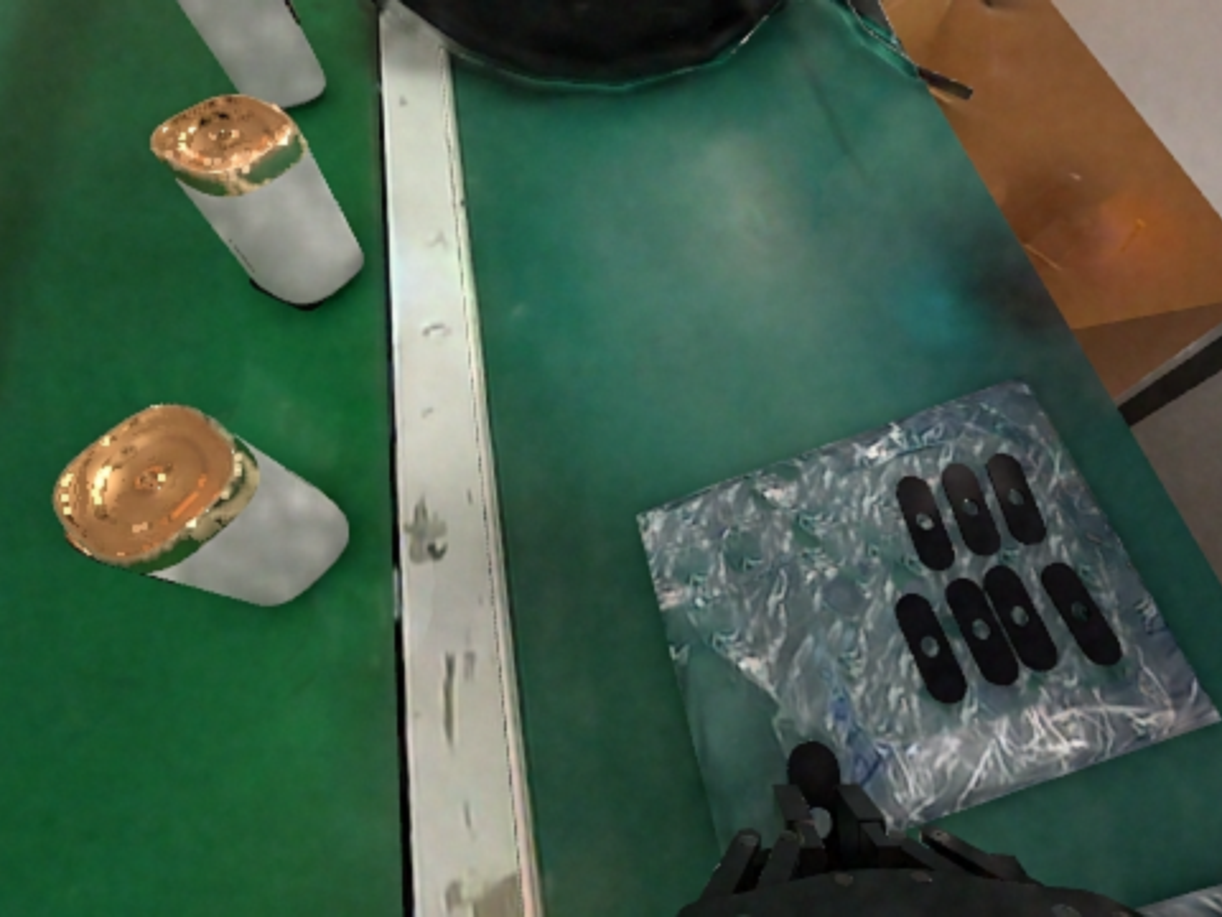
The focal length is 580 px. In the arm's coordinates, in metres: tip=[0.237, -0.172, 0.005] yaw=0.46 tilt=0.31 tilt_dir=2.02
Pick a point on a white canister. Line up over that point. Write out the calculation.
White canister: pixel (143, 513)
Spot straight below the gripper: (787, 797)
Offset right in the image ≈ -0.206 m
Offset up in the image ≈ 0.088 m
Image right, in the arm's axes = (cos(yaw), sin(yaw)) = (cos(0.46), sin(0.46)) = (0.896, 0.444)
Image up, in the arm's axes = (-sin(yaw), cos(yaw)) = (-0.444, 0.896)
Move = offset right × image right + offset up × image up = -0.206 × (0.896, 0.444) + 0.088 × (-0.444, 0.896) = (-0.224, -0.013) m
Target = tip + move = (0.237, -0.172) + (-0.224, -0.013) = (0.013, -0.185) m
Distance to move = √((-0.224)² + (-0.013)²) = 0.224 m
Lined up before the move (within 0.02 m)? 0.224 ≥ 0.02, so no
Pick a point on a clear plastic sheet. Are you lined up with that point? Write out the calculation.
Clear plastic sheet: pixel (800, 584)
Spot straight below the gripper: (787, 797)
Offset right in the image ≈ 0.012 m
Offset up in the image ≈ 0.076 m
Image right, in the arm's axes = (cos(yaw), sin(yaw)) = (cos(0.46), sin(0.46)) = (0.896, 0.444)
Image up, in the arm's axes = (-sin(yaw), cos(yaw)) = (-0.444, 0.896)
Move = offset right × image right + offset up × image up = 0.012 × (0.896, 0.444) + 0.076 × (-0.444, 0.896) = (-0.023, 0.073) m
Target = tip + move = (0.237, -0.172) + (-0.023, 0.073) = (0.214, -0.099) m
Distance to move = √((-0.023)² + 0.073²) = 0.077 m
Lined up (within 0.02 m)? 0.077 ≥ 0.02, so no
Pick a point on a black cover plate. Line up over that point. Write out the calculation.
Black cover plate: pixel (917, 503)
Spot straight below the gripper: (787, 797)
Offset right in the image ≈ 0.065 m
Offset up in the image ≈ 0.109 m
Image right, in the arm's axes = (cos(yaw), sin(yaw)) = (cos(0.46), sin(0.46)) = (0.896, 0.444)
Image up, in the arm's axes = (-sin(yaw), cos(yaw)) = (-0.444, 0.896)
Move = offset right × image right + offset up × image up = 0.065 × (0.896, 0.444) + 0.109 × (-0.444, 0.896) = (0.010, 0.127) m
Target = tip + move = (0.237, -0.172) + (0.010, 0.127) = (0.247, -0.045) m
Distance to move = √(0.010² + 0.127²) = 0.127 m
Lined up before the move (within 0.02 m)? 0.127 ≥ 0.02, so no
